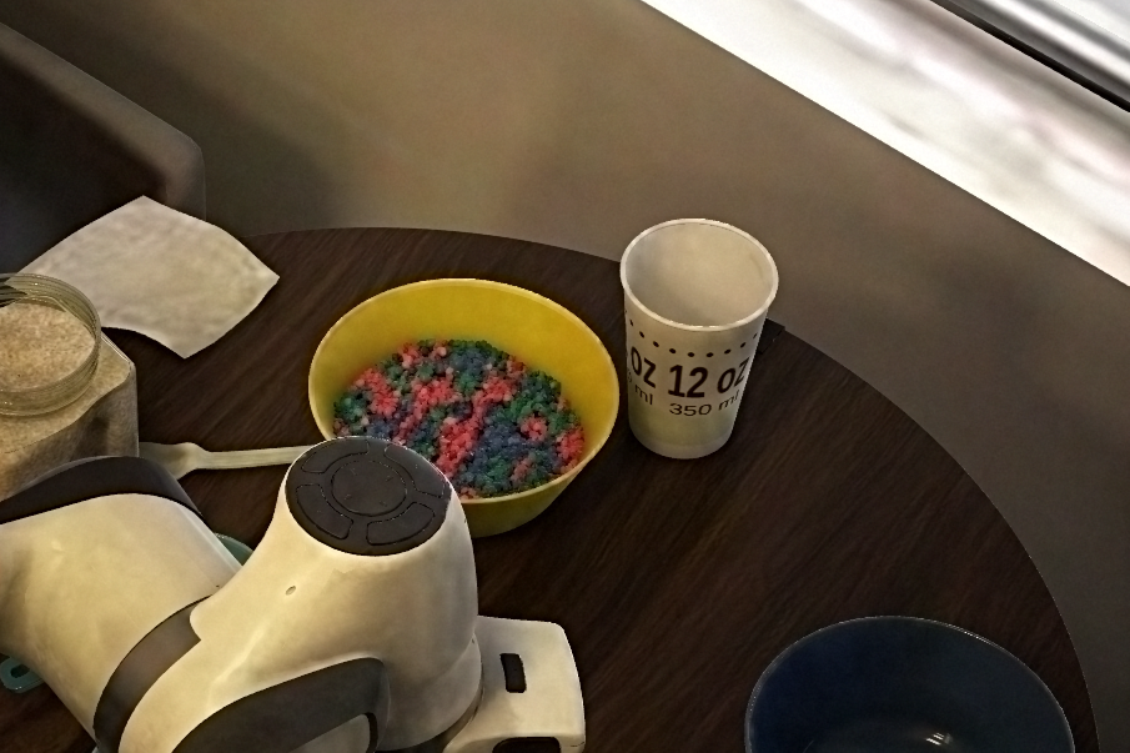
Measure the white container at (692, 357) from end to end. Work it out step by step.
Real size ≈ 14.0 cm
Edge pixels: (698, 218), (698, 457)
Size in the image = 457 - 218 = 239 px
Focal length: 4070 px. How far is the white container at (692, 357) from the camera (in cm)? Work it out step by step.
Distance = focal length * real size / size in the image = 4070 * 14.0 / 239 = 238.4 cm
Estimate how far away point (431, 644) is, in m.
1.721
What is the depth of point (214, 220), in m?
3.507
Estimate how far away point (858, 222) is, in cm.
292.2
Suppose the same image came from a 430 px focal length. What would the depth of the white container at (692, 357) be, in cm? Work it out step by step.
Distance = focal length * real size / size in the image = 430 * 14.0 / 239 = 25.2 cm
